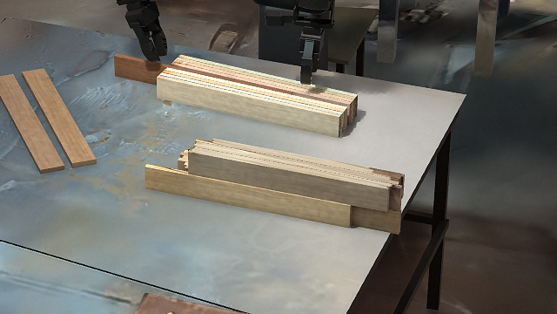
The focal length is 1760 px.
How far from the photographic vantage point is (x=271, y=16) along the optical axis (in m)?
4.55

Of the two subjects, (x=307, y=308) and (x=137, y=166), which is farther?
(x=137, y=166)

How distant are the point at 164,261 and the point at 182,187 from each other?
0.29 m

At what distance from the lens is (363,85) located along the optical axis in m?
4.77

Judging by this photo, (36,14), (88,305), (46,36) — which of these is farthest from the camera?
(36,14)

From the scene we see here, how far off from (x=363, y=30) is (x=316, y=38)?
4.251 ft

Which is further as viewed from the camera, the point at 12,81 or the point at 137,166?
the point at 12,81

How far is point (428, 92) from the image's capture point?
4745 mm

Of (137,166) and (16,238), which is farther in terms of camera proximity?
(137,166)

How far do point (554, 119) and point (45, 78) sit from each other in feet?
6.53

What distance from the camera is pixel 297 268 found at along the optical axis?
4001mm

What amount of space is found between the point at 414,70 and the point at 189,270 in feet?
8.01

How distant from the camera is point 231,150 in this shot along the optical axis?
4211mm

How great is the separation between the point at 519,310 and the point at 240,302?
1.41m

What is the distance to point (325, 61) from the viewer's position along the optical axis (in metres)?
4.99

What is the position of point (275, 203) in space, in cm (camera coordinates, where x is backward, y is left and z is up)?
(-418.5, 0.7, -11.1)

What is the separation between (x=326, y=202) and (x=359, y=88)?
2.278ft

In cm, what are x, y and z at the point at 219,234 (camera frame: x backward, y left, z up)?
(-412.0, 13.7, -18.0)

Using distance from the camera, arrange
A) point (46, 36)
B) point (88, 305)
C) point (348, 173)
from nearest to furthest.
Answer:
point (88, 305)
point (348, 173)
point (46, 36)

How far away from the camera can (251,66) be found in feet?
15.94

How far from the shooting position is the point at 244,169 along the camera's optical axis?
13.689ft

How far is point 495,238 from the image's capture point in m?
5.37

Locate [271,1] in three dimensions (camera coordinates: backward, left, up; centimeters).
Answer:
(-484.0, 2.0, 42.6)
